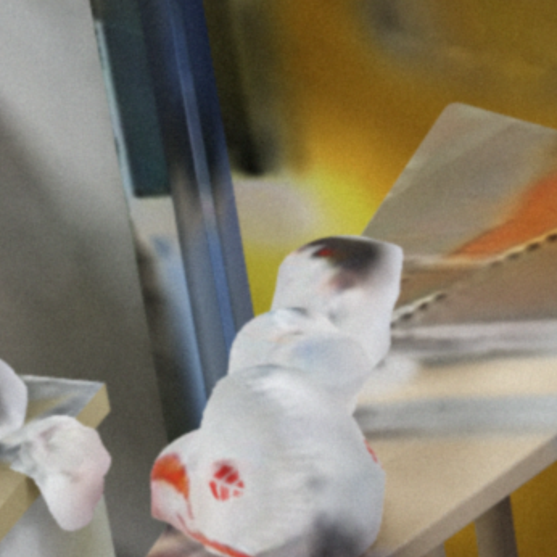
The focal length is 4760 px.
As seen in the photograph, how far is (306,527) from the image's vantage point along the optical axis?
3.591 metres

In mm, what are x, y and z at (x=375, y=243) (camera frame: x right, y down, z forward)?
(78, -28, 3820)

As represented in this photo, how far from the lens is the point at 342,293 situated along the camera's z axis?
149.52 inches

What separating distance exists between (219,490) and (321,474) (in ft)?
0.257

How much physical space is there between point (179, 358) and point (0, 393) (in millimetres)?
829

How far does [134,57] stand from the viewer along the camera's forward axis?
438.4 cm

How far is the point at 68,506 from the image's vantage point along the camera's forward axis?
144.91 inches

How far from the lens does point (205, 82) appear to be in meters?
4.473

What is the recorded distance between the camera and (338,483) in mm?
3600

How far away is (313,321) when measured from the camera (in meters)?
3.757

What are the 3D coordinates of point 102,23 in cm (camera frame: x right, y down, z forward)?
(-16.2, -23.5, 437.8)

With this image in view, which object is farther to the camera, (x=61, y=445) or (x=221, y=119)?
(x=221, y=119)

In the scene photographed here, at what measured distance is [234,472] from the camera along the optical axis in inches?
141.63

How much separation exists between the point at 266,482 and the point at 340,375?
161 millimetres

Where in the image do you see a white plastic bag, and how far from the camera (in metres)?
(239, 491), 3.593 metres

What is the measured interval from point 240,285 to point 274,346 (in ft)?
2.856

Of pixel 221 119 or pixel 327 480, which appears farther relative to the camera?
pixel 221 119
